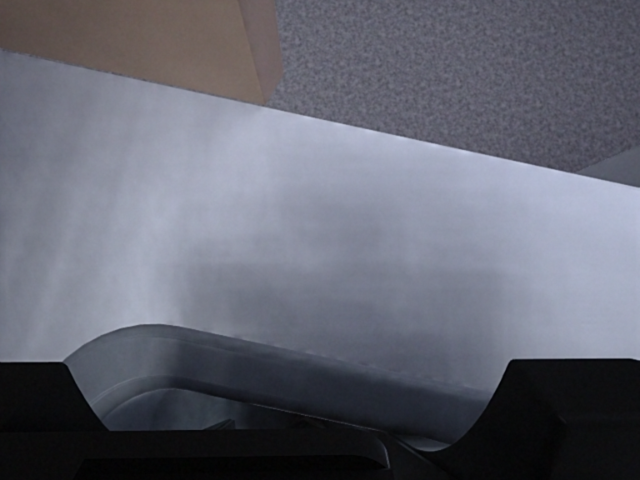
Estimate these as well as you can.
true distance pixel [425, 469] to pixel [492, 414]: 34 millimeters
lens-to-pixel [323, 436] distance: 38 millimeters
pixel [151, 448] depth estimate: 36 millimeters
